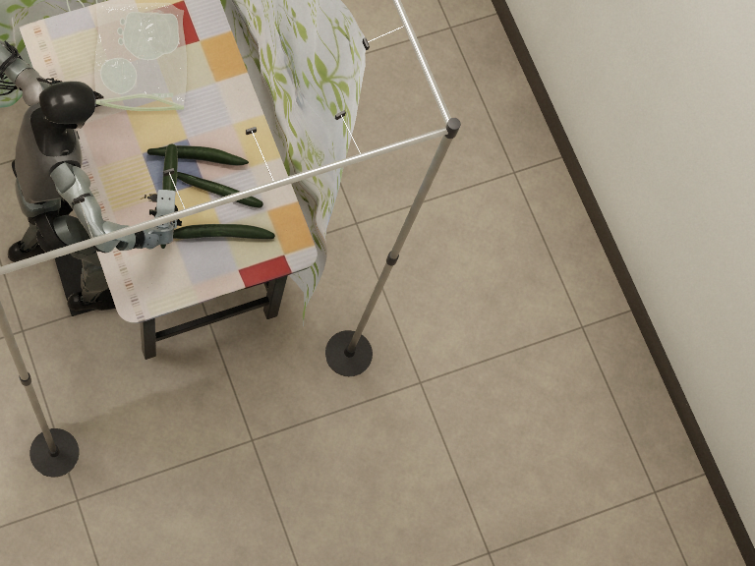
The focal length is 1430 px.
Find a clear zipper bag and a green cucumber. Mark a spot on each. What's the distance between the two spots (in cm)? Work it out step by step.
Clear zipper bag: pixel (150, 46), depth ≈ 421.1 cm
Green cucumber: pixel (201, 231), depth ≈ 410.0 cm
Difference across the image ≈ 56.7 cm
Depth difference = 421.1 − 410.0 = 11.1 cm
Straight-line distance = √(difference across the image² + depth difference²) = √(56.7² + 11.1²) = 57.8 cm
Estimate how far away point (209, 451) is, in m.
4.701
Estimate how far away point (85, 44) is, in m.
4.304
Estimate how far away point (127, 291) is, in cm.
407.5
